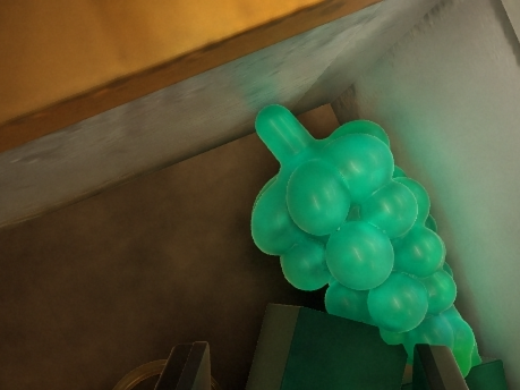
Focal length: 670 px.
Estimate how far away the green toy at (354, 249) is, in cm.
15.5
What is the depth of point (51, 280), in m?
0.161
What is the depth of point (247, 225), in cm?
17.7
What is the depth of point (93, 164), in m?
0.132
